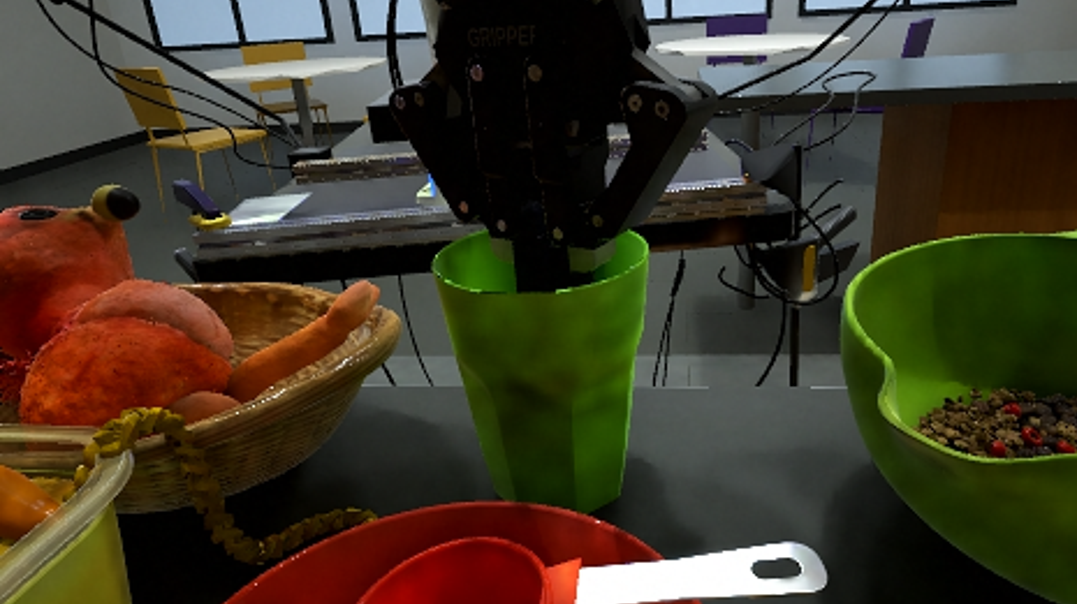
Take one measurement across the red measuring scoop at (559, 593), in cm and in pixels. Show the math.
True span ≈ 13.0 cm
Edge pixels: (365, 593), (817, 593)
Span in pixels = 817 - 365 = 452 px
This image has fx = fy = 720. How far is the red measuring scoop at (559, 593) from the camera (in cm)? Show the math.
Depth = focal length · true span / span in pixels = 720 · 13.0 / 452 = 20.7 cm
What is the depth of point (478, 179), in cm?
30.0
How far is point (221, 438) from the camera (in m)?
0.27
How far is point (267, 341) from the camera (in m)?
0.41
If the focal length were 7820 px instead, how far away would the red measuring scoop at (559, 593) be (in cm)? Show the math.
Depth = focal length · true span / span in pixels = 7820 · 13.0 / 452 = 224.9 cm
